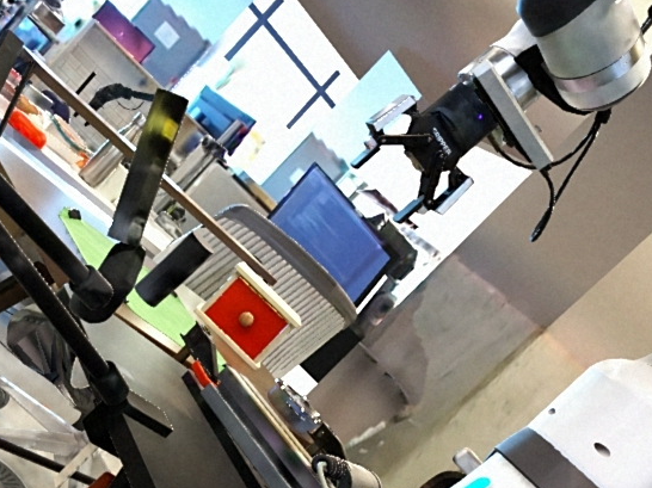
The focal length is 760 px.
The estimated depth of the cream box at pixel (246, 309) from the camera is 4 ft.
